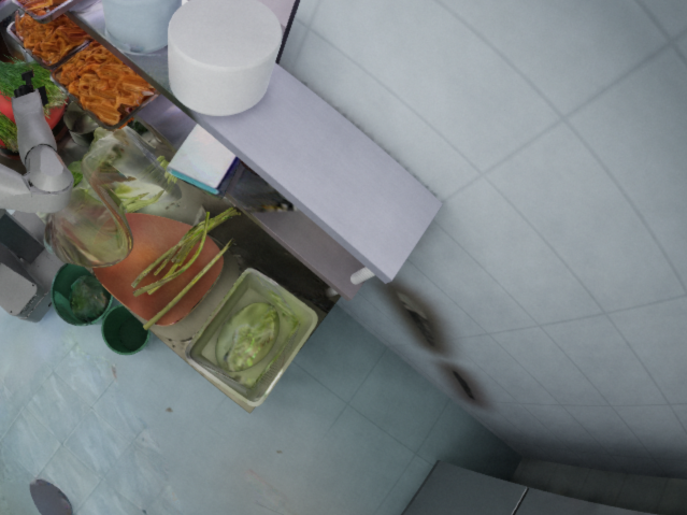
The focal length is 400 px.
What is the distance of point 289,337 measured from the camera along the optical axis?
146.0cm

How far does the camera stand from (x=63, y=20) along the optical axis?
1.047 meters

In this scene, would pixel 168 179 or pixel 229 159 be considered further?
pixel 168 179

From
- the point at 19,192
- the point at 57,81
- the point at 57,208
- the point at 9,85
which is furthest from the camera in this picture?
the point at 9,85

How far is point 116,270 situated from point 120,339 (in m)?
0.908

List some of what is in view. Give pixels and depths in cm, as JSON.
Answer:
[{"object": "clear plastic bag", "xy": [85, 232], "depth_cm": 115.1}]

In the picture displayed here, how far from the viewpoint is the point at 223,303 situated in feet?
4.318

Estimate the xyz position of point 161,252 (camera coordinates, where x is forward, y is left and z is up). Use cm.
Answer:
(134.1, 64.9, 1.9)

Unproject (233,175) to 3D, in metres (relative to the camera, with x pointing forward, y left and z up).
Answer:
(1.237, 0.349, 0.262)

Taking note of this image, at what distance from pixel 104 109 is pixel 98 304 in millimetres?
1123

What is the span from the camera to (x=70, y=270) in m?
1.731

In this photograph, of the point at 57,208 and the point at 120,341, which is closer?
the point at 57,208

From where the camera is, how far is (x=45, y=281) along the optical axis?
167.3cm

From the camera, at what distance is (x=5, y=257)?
147.8cm

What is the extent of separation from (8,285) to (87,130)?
33.90 inches

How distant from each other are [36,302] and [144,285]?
3.016 ft

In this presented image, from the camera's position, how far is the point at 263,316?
1.433m

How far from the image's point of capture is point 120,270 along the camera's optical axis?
50.09 inches
